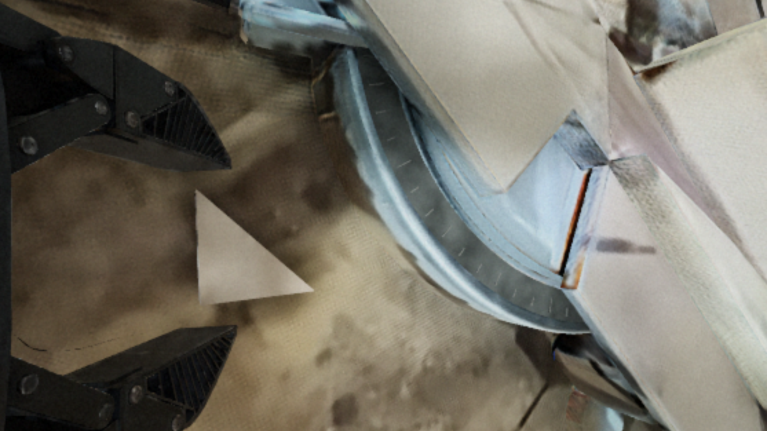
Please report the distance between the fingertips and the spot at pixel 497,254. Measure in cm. About 13.8 cm
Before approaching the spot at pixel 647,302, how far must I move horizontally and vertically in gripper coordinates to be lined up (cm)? Right: 21.3 cm and down: 3.1 cm
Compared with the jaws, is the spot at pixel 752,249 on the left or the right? Right
